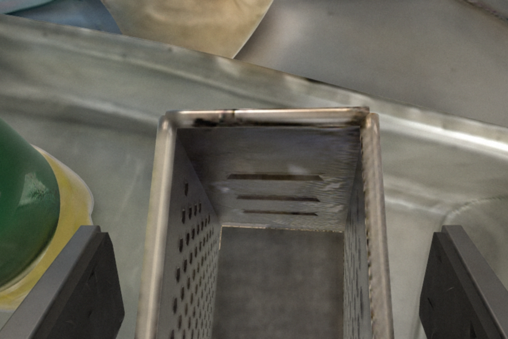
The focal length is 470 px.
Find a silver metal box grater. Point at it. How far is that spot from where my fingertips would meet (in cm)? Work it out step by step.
Where the fingertips would meet: at (271, 274), depth ≈ 10.4 cm
Silver metal box grater: at (220, 176), depth ≈ 12.7 cm
Ahead = object depth - fingertip depth = 12.7 - 10.4 = 2.3 cm
Right of the fingertips ≈ -1.4 cm
Down from the fingertips ≈ -2.1 cm
Total distance = sqrt(ahead^2 + right^2 + down^2) = sqrt(2.3^2 + (-1.4)^2 + (-2.1)^2) = 3.4 cm
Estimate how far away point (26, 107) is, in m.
0.25
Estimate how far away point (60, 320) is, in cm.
7.7
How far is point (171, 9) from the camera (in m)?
0.21
